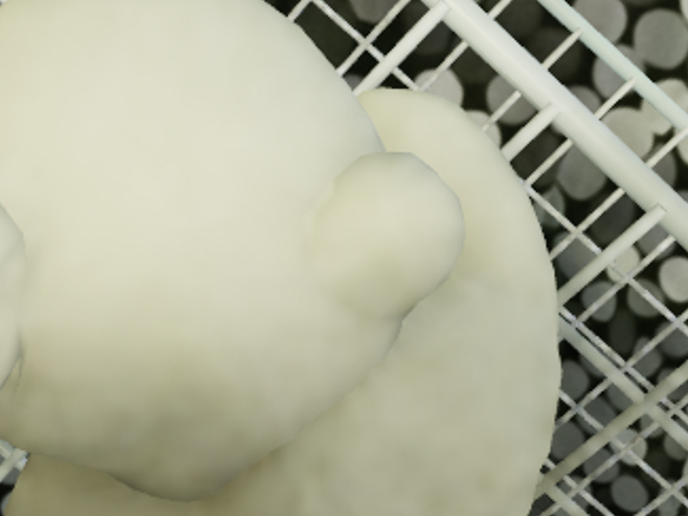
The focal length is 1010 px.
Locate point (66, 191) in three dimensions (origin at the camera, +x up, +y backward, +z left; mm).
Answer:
(8, -120, 33)

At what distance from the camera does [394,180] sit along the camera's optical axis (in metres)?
0.13

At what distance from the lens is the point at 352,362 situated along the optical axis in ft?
0.46

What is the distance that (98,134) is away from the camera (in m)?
0.12

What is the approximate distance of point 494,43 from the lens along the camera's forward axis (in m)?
0.18

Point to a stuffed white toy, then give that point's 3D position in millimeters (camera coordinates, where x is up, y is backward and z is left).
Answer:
[375, 286], at (-4, -132, -4)

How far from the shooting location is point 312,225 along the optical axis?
129mm

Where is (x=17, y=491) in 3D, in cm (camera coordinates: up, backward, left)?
(-3.6, -15.9, 5.0)

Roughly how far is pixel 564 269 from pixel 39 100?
17.79 inches

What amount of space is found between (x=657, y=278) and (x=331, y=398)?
0.44 meters

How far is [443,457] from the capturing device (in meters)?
0.14

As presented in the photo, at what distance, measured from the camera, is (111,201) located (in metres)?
0.12

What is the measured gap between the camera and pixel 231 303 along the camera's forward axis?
125 mm
